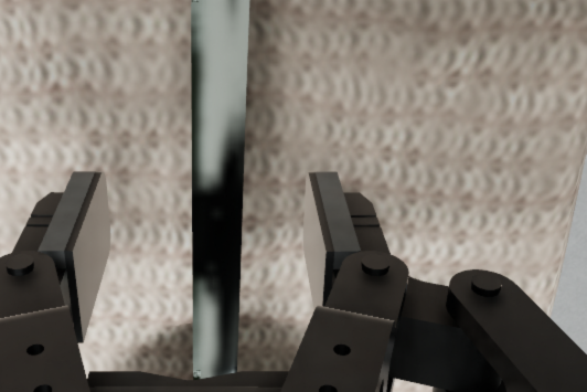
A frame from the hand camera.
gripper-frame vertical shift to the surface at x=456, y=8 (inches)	1.7 up
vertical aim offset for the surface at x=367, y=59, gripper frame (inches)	1.2 up
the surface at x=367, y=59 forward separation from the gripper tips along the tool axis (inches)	0.8
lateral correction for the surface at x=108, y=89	left
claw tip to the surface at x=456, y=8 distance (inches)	3.0
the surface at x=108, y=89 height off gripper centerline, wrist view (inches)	0.9 up
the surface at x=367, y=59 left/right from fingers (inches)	1.5 right
